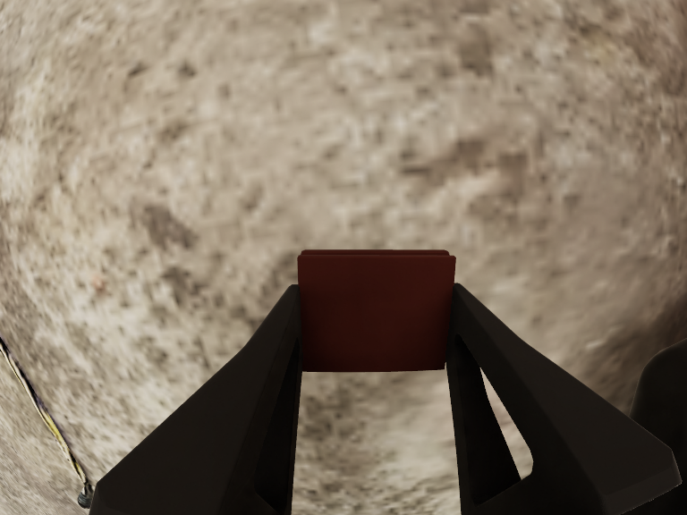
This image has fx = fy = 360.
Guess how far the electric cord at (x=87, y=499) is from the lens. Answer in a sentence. Along the camera's viewing axis, the electric cord at (x=87, y=499) is 22.1 cm out.
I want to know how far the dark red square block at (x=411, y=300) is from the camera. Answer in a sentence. The dark red square block at (x=411, y=300) lies at roughly 9.9 cm from the camera.
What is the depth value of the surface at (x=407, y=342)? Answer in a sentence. In camera coordinates, the surface at (x=407, y=342) has a depth of 10.2 cm.
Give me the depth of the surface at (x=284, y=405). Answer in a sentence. The camera is separated from the surface at (x=284, y=405) by 8.7 cm.
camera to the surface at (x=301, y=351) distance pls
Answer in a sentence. The picture puts the surface at (x=301, y=351) at a depth of 10.1 cm.
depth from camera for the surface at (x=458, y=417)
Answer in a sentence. The depth of the surface at (x=458, y=417) is 8.9 cm.
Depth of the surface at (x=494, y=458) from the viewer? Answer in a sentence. The surface at (x=494, y=458) lies at roughly 7.9 cm from the camera.
